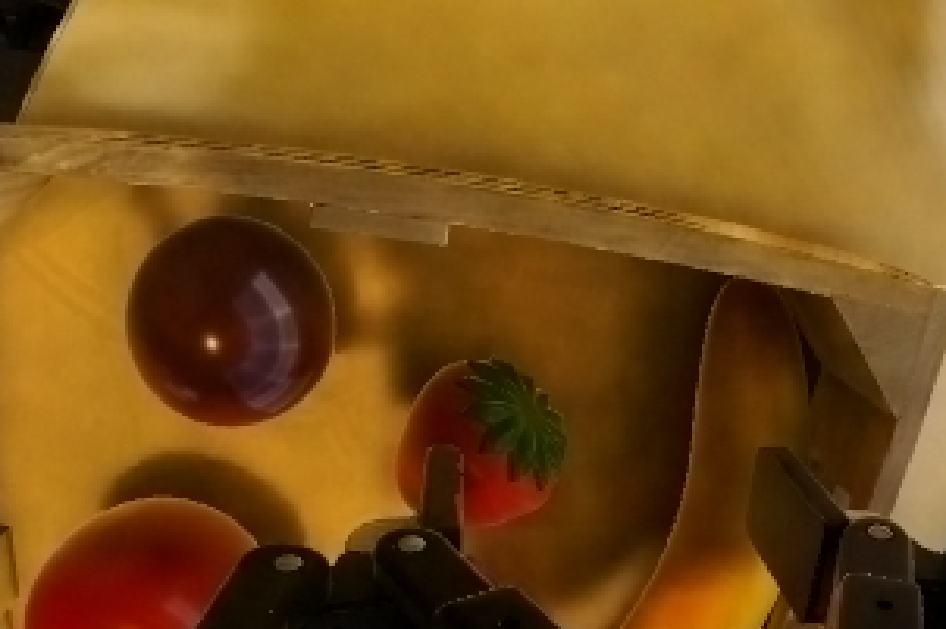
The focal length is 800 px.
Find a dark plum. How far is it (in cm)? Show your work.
Position in the image: (255, 352)
Edges: (230, 215), (230, 425)
Size in pixels = 425 - 215 = 210 px
Actual size ≈ 5.1 cm
Distance from the camera = focal length · actual size / size in pixels = 800 · 5.1 / 210 = 19.4 cm
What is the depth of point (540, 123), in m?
0.21
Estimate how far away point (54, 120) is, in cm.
20.8
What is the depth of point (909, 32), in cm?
20.1
